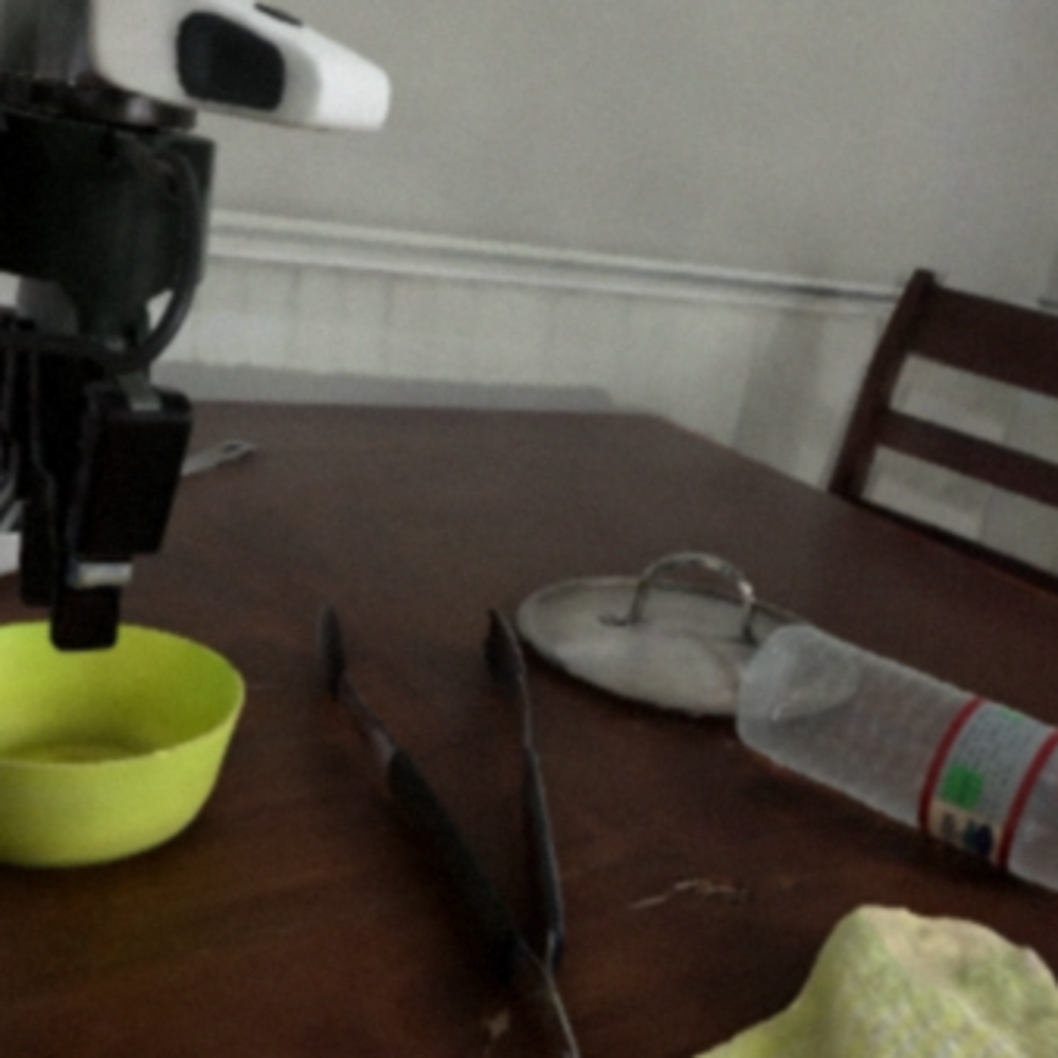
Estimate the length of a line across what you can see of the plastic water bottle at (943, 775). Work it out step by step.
True size: about 6.1 cm
Endpoints: (921, 828), (976, 696)
Size in pixels = sqrt((976 - 921)^2 + (828 - 696)^2) = 143 px
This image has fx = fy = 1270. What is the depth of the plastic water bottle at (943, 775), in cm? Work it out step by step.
Depth = focal length * true size / size in pixels = 1270 * 6.1 / 143 = 54.2 cm
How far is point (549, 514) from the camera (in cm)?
93.1
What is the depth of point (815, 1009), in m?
0.415
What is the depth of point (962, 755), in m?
0.523
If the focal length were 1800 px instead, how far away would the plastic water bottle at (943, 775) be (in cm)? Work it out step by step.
Depth = focal length * true size / size in pixels = 1800 * 6.1 / 143 = 76.8 cm
